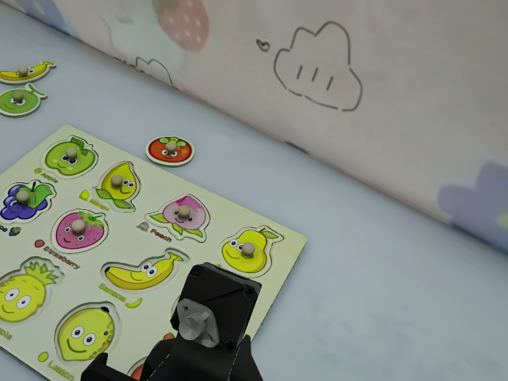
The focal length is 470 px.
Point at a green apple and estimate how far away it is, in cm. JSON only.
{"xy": [66, 161], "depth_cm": 49.2}
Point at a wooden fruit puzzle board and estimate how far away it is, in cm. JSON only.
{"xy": [55, 303], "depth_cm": 38.6}
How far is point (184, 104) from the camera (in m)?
0.579
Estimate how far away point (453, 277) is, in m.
0.434
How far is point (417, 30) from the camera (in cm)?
33.6
